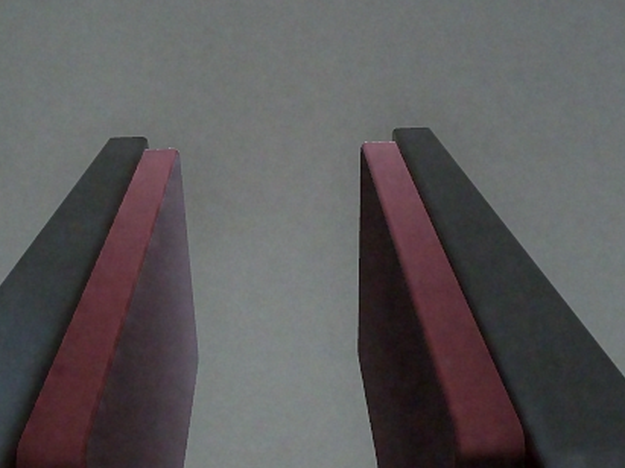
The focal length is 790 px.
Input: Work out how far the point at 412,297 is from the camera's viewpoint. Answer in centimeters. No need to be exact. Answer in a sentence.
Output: That's 5cm.
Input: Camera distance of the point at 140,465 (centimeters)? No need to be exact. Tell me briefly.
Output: Close to 5cm.
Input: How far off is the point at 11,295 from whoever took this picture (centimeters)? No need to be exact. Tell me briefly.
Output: Looks like 4cm.
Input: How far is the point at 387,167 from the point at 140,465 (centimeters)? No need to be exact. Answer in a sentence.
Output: I get 3cm.
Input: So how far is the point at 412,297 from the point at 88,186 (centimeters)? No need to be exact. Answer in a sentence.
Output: The distance is about 3cm.
